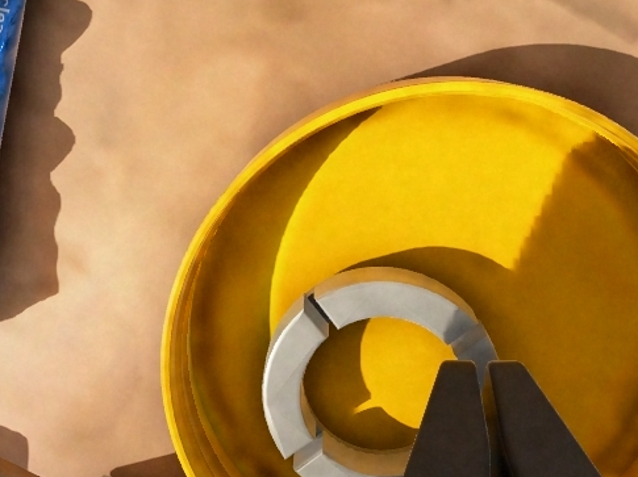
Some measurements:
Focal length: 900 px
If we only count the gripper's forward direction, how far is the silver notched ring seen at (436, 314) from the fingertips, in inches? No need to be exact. 1
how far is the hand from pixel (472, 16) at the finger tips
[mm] 64
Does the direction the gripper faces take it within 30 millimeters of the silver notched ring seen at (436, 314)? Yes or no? yes
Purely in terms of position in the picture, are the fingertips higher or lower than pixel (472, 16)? lower
